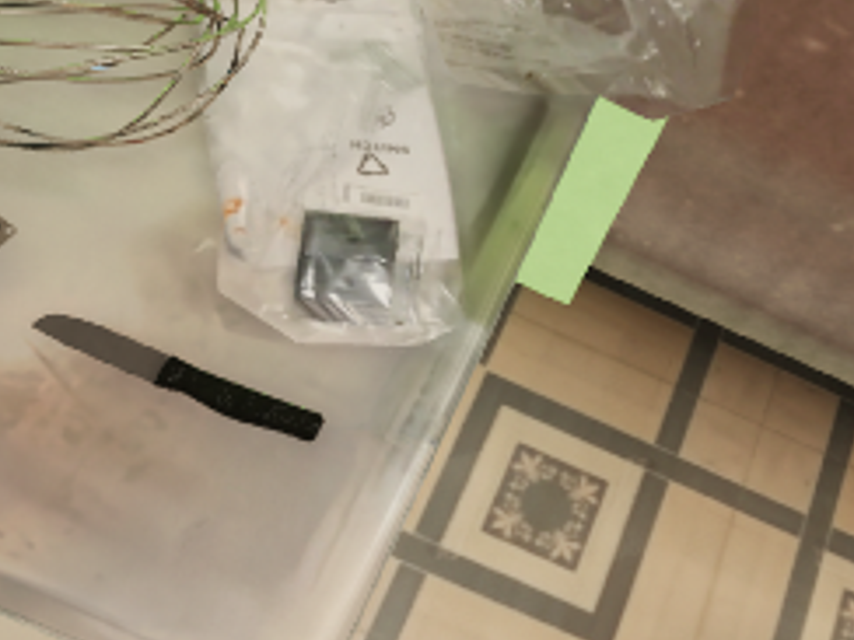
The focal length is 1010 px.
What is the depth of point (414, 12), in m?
0.859
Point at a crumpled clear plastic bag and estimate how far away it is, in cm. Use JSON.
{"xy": [624, 19], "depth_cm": 80.9}
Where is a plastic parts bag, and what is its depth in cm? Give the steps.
Position in the image: (299, 208)
Endpoints: (214, 177), (444, 157)
Size in the image = sqrt((444 - 214)^2 + (177 - 157)^2) = 231 px
Actual size: about 18.4 cm
Distance from the camera = focal length * actual size / size in the image = 1010 * 18.4 / 231 = 80.5 cm
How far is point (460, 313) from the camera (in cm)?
78.3
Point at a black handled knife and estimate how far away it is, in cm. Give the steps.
Position in the image: (232, 403)
Endpoints: (38, 321), (318, 433)
Size in the image = sqrt((318 - 38)^2 + (433 - 321)^2) = 302 px
Actual size: about 21.1 cm
Distance from the camera = focal length * actual size / size in the image = 1010 * 21.1 / 302 = 70.6 cm
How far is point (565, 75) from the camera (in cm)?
84.9
